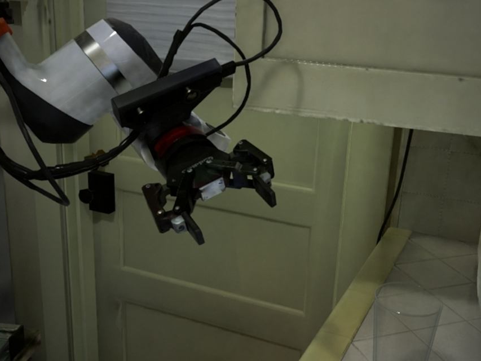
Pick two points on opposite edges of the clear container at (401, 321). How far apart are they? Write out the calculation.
Physical size ≈ 8.0 cm
Edges: (373, 321), (438, 322)
Apparent size = √((438 - 373)² + (322 - 321)²) = 65 px
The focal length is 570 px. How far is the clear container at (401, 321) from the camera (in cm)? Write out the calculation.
Depth = focal length · physical size / apparent size = 570 · 8.0 / 65 = 70.2 cm
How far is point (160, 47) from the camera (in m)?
1.558
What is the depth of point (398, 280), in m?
1.074
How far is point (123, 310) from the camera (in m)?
1.878
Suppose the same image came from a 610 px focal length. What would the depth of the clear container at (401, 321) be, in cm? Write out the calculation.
Depth = focal length · physical size / apparent size = 610 · 8.0 / 65 = 75.1 cm
